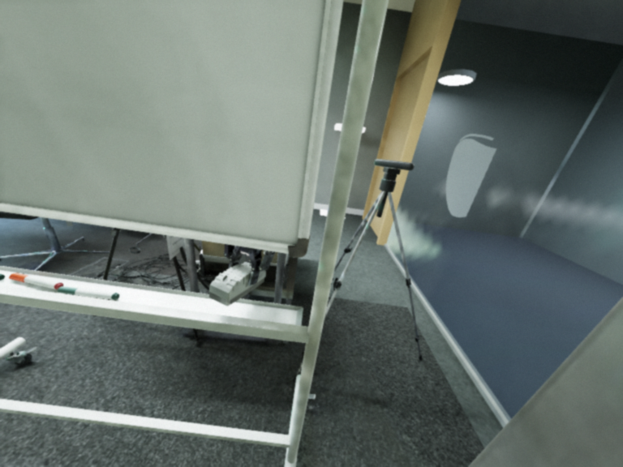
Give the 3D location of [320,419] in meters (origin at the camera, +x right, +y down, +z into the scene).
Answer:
(0.037, 0.801, 0.880)

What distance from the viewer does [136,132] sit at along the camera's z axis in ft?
1.058

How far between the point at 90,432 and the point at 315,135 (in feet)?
4.206

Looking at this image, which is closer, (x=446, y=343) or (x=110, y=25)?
(x=110, y=25)

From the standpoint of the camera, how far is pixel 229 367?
1.027 metres

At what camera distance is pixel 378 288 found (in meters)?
1.814

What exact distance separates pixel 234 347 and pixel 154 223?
3.250 ft

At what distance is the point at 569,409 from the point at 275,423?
3.001 ft

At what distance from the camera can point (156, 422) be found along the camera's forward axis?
64.3 centimetres

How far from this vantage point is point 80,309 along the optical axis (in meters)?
0.451

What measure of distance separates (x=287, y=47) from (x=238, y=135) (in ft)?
0.438

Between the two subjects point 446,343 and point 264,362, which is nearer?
point 264,362

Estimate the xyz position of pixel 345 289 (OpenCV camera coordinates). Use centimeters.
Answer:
(29.2, 47.7, 173.1)

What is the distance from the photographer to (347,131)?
292mm

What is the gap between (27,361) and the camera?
3.028ft

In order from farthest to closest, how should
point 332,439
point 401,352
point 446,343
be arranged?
point 446,343 → point 401,352 → point 332,439

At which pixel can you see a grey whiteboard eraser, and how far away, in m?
(237, 276), 0.468 m

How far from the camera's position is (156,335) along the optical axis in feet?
3.715
